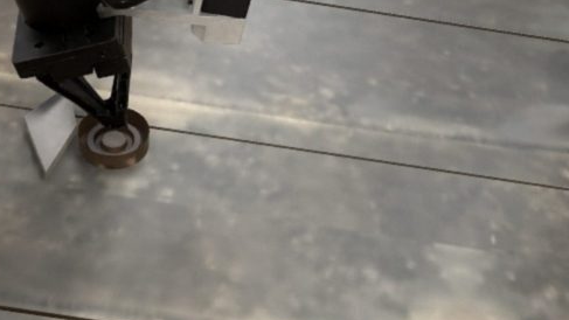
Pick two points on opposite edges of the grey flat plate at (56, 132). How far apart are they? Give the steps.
Physical size ≈ 3.3 cm
Edge pixels: (32, 142), (77, 125)
Size in pixels = √((77 - 32)² + (142 - 125)²) = 48 px
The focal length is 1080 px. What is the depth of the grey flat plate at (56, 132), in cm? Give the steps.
Depth = focal length × physical size / size in pixels = 1080 × 3.3 / 48 = 74.2 cm
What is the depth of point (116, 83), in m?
0.706
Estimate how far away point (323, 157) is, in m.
0.761
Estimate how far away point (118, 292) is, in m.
0.654
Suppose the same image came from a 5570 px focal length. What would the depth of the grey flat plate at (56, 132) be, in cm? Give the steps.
Depth = focal length × physical size / size in pixels = 5570 × 3.3 / 48 = 382.9 cm
